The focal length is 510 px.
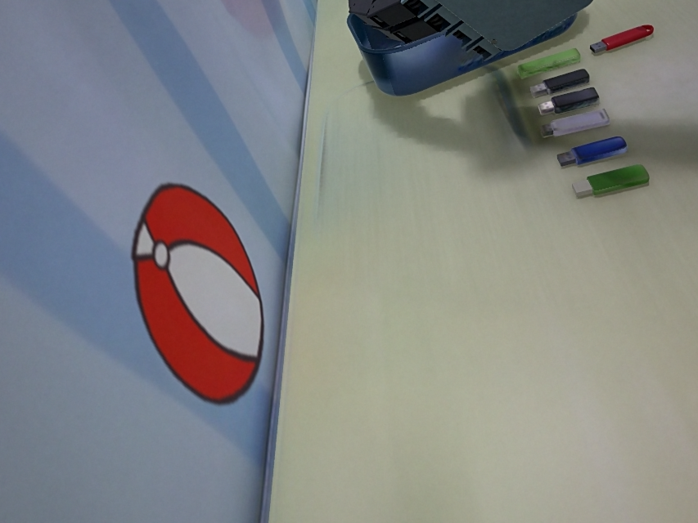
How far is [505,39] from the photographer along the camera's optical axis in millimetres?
430

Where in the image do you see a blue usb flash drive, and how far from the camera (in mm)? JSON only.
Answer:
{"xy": [610, 145], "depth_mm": 420}

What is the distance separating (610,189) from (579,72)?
0.17m

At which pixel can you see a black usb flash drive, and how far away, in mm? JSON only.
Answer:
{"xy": [562, 79], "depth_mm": 500}

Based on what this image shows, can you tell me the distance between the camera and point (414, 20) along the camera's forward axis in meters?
0.44

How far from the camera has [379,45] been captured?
67.2cm

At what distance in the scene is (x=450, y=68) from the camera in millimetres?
563

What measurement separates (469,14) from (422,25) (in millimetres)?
45

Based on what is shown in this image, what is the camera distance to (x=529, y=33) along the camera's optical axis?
1.373 feet

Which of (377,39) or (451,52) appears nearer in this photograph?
(451,52)

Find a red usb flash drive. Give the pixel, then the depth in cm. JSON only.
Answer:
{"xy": [637, 33], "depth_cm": 50.9}

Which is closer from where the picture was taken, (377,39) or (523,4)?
(523,4)

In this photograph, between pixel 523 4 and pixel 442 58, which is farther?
pixel 442 58

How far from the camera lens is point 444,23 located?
1.435 feet

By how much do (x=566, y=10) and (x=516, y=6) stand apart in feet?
0.12

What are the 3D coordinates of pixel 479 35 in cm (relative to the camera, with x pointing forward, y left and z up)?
(43.3, -11.1, 19.1)

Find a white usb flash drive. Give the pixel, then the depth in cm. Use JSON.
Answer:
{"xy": [577, 125], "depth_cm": 45.1}

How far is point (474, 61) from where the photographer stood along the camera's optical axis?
56.3 cm

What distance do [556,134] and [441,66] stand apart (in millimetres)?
165

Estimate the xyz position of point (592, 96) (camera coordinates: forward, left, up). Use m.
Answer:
(0.469, -0.224, 0.153)

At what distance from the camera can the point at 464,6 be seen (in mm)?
405
